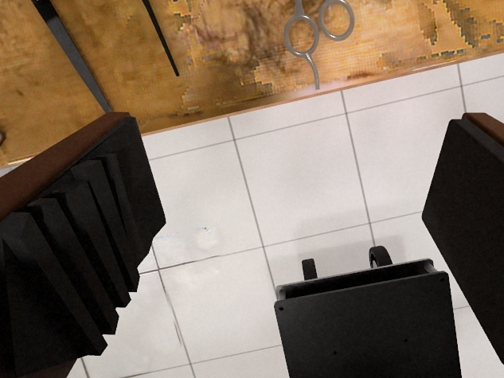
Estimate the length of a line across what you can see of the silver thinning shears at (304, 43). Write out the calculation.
Real size ≈ 2.1 cm
Endpoints: (285, 43), (318, 43)
Size in pixels = 318 − 285 = 33 px
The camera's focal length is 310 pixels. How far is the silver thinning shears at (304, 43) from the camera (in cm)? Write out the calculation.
Depth = focal length × real size / size in pixels = 310 × 2.1 / 33 = 19.7 cm
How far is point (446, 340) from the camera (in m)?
0.851
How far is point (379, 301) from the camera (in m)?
0.835
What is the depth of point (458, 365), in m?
0.862
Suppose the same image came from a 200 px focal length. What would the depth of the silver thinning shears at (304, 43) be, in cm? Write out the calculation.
Depth = focal length × real size / size in pixels = 200 × 2.1 / 33 = 12.7 cm
